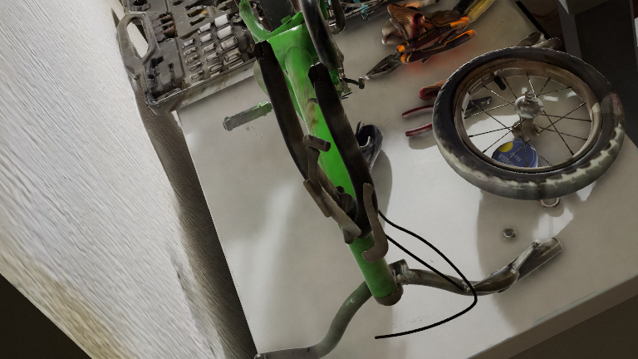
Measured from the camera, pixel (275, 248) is 156 cm away.
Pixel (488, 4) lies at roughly 172 cm from the camera.
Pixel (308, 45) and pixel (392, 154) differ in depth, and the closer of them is pixel (308, 45).
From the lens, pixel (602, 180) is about 143 cm away.
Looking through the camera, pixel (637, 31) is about 224 cm away.
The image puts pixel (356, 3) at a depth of 177 cm.
